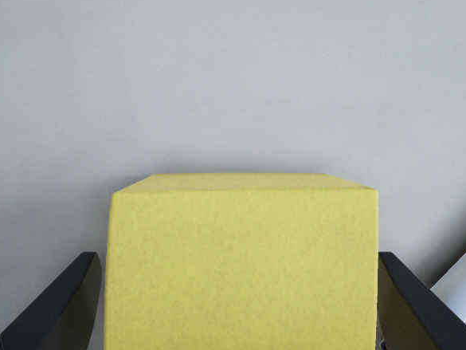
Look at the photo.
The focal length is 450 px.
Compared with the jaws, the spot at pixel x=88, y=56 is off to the left.
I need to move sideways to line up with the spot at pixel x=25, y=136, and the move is 7.3 centimeters to the left.
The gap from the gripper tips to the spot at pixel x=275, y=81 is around 6.3 centimeters.
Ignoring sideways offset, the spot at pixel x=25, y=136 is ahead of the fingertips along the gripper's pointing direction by 4.1 centimeters.
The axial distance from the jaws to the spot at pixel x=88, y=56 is 5.5 centimeters.
